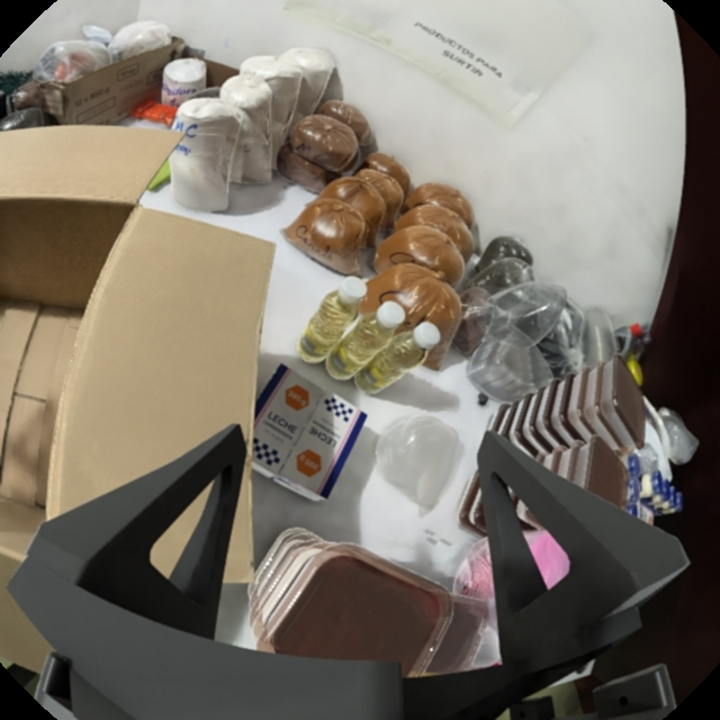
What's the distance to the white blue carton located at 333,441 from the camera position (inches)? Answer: roughly 14.4 inches
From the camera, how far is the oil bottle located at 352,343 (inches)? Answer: roughly 15.9 inches
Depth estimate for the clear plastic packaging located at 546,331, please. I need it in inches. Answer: roughly 22.1 inches
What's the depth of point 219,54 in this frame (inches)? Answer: roughly 19.8 inches
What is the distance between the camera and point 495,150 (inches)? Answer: roughly 21.7 inches
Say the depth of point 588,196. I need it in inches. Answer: roughly 20.9 inches
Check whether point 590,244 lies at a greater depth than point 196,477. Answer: yep
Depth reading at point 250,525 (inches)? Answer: roughly 7.2 inches
